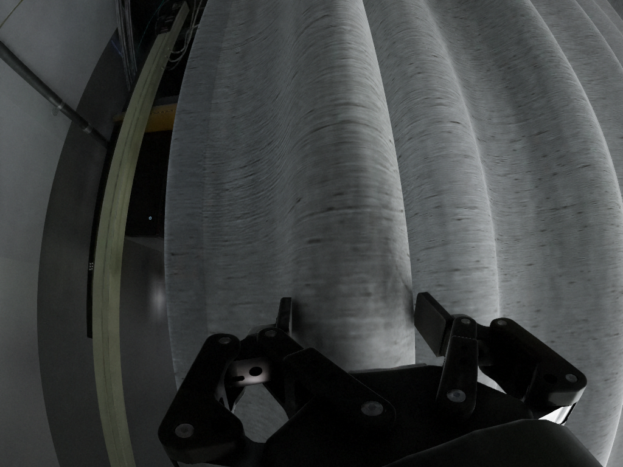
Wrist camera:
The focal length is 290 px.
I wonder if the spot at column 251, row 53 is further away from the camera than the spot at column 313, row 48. Yes.
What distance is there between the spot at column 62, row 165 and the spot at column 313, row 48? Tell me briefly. 118.7 centimetres or so.
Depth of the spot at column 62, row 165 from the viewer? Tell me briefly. Maybe 81.4 centimetres.
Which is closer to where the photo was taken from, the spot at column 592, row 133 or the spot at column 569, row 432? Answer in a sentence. The nearer one is the spot at column 569, row 432.
